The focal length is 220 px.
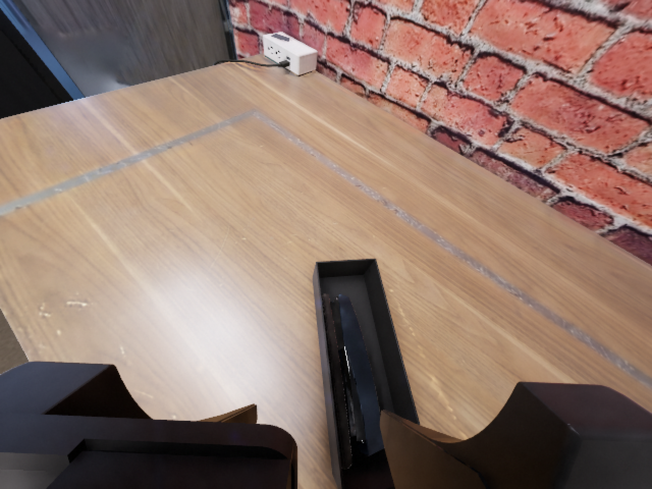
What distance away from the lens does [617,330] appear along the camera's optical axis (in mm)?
331

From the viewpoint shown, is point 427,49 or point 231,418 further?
point 427,49

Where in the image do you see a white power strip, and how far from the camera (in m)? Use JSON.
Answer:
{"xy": [307, 63], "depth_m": 0.581}

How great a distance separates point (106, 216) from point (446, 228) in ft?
1.75

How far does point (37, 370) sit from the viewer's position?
4.2 centimetres

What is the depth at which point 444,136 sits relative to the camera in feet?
1.68

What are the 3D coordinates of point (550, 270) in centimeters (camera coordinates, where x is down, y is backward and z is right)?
(4.5, -37.2, 38.6)

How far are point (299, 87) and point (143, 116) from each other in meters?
0.36

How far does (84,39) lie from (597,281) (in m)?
2.17

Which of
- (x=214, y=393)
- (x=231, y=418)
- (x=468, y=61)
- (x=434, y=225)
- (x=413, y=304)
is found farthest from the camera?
(x=468, y=61)

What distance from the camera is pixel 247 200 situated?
0.36 metres

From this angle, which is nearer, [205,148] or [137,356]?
[137,356]

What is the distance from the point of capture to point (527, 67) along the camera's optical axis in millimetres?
369

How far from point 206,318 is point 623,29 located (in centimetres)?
66.7

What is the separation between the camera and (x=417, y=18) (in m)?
0.42

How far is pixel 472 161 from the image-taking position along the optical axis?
508 millimetres

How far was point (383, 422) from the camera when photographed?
0.12 meters

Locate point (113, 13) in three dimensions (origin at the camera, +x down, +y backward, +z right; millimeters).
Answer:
(-1205, -1131, -1109)
